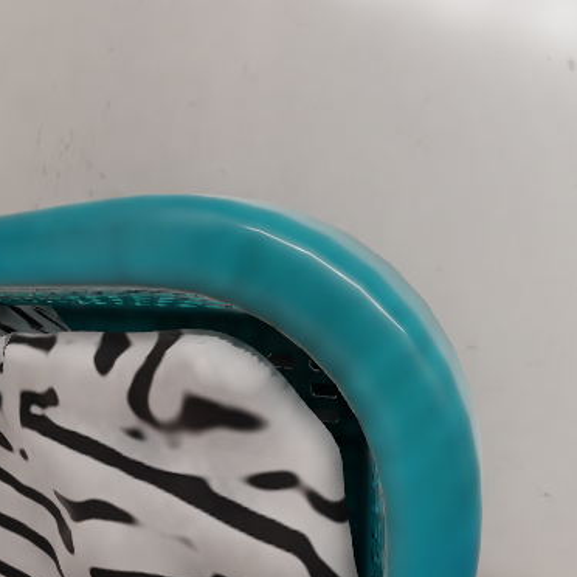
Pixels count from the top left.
**Question:** Say the depth of the surface at (x=48, y=419). Answer in centimetres.
**Answer:** Relative to the camera, the surface at (x=48, y=419) sits at a depth of 10.4 cm.

**Question:** What's the extra depth of the surface at (x=38, y=93) beyond the surface at (x=258, y=183)? Answer in centimetres.
**Answer:** Depth-wise, the surface at (x=38, y=93) exceeds the surface at (x=258, y=183) by 3.9 cm.

**Question:** how far apart the surface at (x=48, y=419) and the surface at (x=258, y=183)
Answer in centimetres.
**Answer:** Between the surface at (x=48, y=419) and the surface at (x=258, y=183), the distance is 11.0 cm.

**Question:** Find the real distance, not the image one, between the surface at (x=11, y=314) and the surface at (x=554, y=537). Answer in centimetres.
**Answer:** The segment joining the surface at (x=11, y=314) and the surface at (x=554, y=537) has a length of 22.0 cm.

**Question:** Depth of the surface at (x=554, y=537) from the viewer? Answer in centimetres.
**Answer:** The picture puts the surface at (x=554, y=537) at a depth of 14.7 cm.

**Question:** Straight-line distance, the surface at (x=38, y=93) to the surface at (x=481, y=419)? Answer in centimetres.
**Answer:** The direct distance between the surface at (x=38, y=93) and the surface at (x=481, y=419) works out to 25.6 cm.

**Question:** How far is the surface at (x=351, y=171) from where the picture was taken? Answer in centimetres.
**Answer:** As far as I can tell, the surface at (x=351, y=171) is 16.1 cm from the camera.

